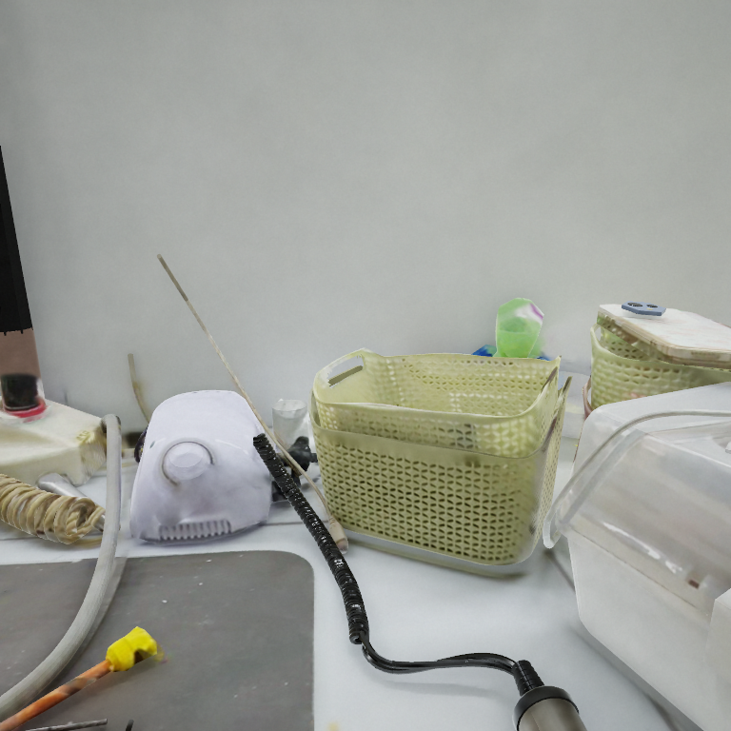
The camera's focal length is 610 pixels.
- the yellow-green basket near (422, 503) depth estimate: 0.384 m
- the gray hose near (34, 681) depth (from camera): 0.278 m
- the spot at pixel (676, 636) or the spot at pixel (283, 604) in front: The spot at pixel (676, 636)
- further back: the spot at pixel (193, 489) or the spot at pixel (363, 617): The spot at pixel (193, 489)
